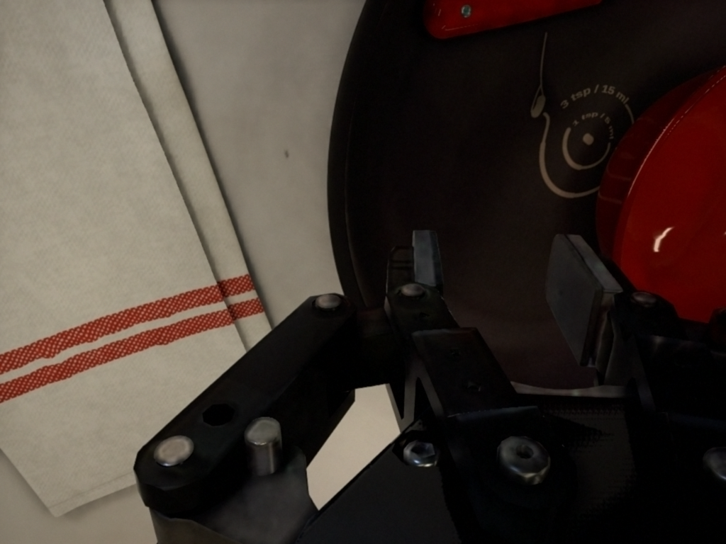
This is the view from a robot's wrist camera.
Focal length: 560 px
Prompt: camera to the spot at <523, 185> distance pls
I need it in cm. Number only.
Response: 29.8

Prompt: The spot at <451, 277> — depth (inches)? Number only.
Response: 12.2

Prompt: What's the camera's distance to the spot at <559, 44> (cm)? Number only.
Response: 27.0

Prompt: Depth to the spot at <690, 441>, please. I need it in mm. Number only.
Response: 74

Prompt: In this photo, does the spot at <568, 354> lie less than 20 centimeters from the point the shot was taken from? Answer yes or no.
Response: no

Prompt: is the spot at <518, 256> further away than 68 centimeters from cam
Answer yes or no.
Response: no

